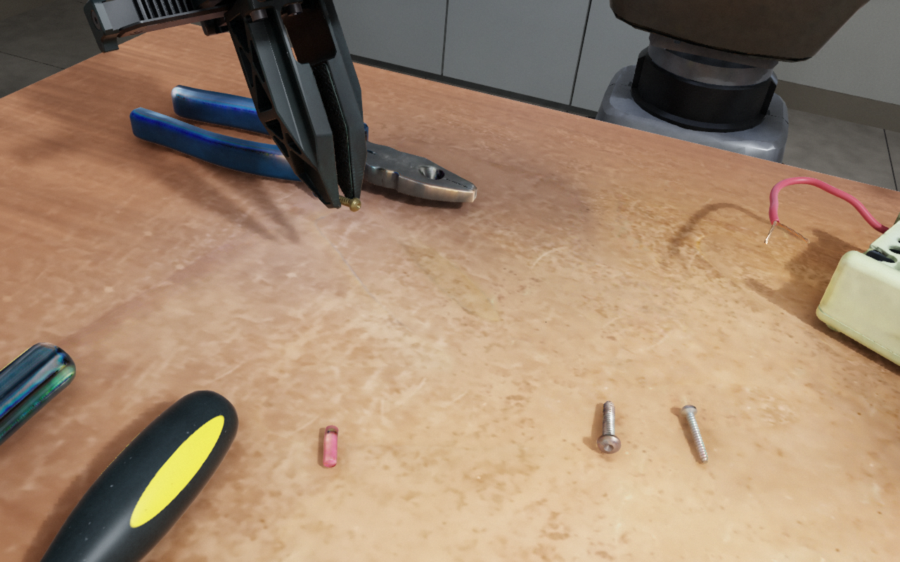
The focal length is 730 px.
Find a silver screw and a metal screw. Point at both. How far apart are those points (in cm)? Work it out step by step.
Silver screw: pixel (690, 418), depth ≈ 25.6 cm
Metal screw: pixel (614, 442), depth ≈ 24.1 cm
Offset in the image plane ≈ 3.1 cm
Depth offset = 25.6 - 24.1 = 1.5 cm
Distance = √(offset in the image plane² + depth offset²) = √(3.1² + 1.5²) = 3.4 cm
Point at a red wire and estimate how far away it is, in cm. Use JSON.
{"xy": [773, 192], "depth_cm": 32.3}
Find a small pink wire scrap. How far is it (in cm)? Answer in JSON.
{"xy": [328, 446], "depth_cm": 23.3}
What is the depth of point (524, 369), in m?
0.274
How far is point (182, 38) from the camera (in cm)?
49.5
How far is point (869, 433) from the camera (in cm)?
26.3
